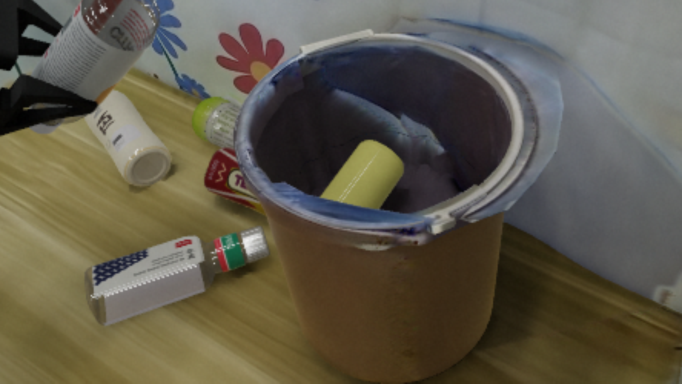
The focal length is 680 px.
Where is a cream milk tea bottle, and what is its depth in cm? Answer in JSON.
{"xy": [135, 160], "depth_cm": 88.0}
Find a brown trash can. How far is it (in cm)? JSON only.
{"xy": [417, 304], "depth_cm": 59.3}
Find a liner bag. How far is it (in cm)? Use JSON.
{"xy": [283, 137], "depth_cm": 67.1}
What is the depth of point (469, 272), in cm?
60.2
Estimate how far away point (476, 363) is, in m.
0.706
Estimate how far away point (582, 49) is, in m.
0.627
